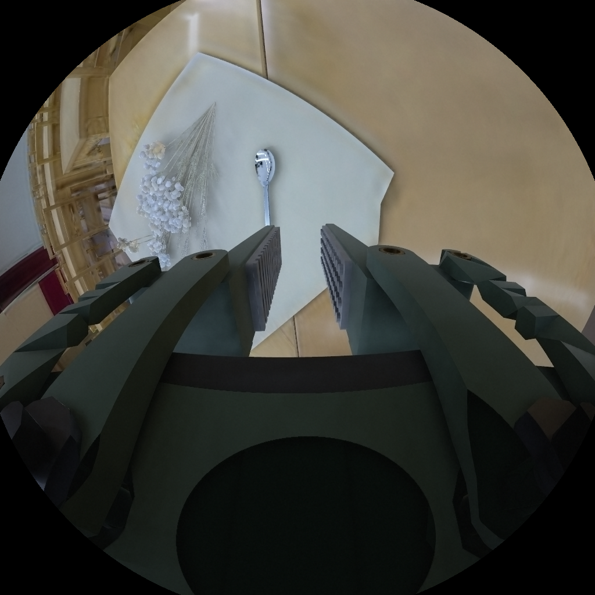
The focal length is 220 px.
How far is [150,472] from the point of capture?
1.0cm

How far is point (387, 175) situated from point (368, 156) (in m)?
0.027

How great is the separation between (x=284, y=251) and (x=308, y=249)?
0.033 metres

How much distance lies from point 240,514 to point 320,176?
0.244 m

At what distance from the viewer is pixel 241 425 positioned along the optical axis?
0.051 ft

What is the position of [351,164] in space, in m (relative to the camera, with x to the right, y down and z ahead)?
(0.054, -0.132, 0.187)

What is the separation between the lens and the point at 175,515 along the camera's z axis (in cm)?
0.8

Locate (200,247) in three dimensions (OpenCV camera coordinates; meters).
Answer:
(-0.160, -0.082, 0.332)

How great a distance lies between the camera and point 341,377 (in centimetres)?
2.1

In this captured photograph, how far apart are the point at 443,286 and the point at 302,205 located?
228 millimetres

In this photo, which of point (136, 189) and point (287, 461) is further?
point (136, 189)

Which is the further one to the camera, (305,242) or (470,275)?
(305,242)

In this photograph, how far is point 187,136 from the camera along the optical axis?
0.222 metres

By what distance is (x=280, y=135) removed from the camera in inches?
7.69

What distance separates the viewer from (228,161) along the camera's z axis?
234 mm

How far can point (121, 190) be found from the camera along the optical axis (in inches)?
13.95

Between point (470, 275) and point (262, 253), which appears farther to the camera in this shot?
point (262, 253)
